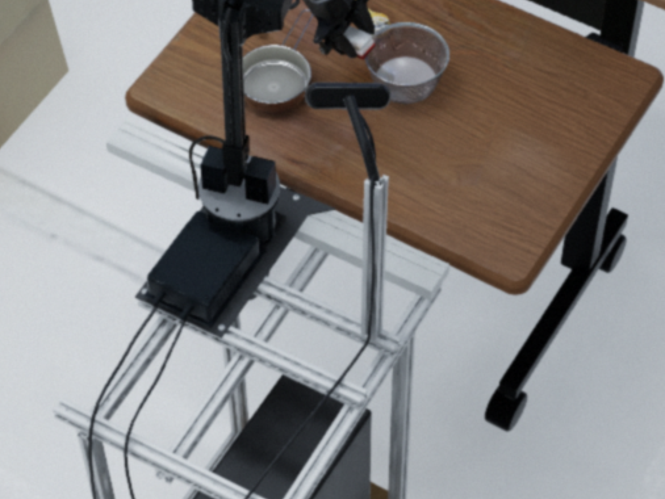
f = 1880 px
[request] Which is closer: point column 279, row 20, the silver metal container located at column 266, row 79?
(A) point column 279, row 20 (B) the silver metal container located at column 266, row 79
[reply] A
[request] How far is point column 384, row 348 from me, looking through this camera?
(A) 228 cm (B) 143 cm (C) 363 cm (D) 580 cm
[reply] A
[request] Estimate the camera's range to point column 404, row 411.
(A) 119 cm (B) 245 cm
[reply] B
[request] what is distance of point column 352, row 54 to the camera
(A) 1731 cm (B) 244 cm (C) 469 cm (D) 901 cm
[reply] B
[request] please estimate depth for point column 342, row 11
(A) 423 cm (B) 745 cm (C) 240 cm (D) 1311 cm
[reply] C
[request] Point column 154, row 286 is less than 350 cm from camera, true?
(A) Yes (B) No
[reply] A
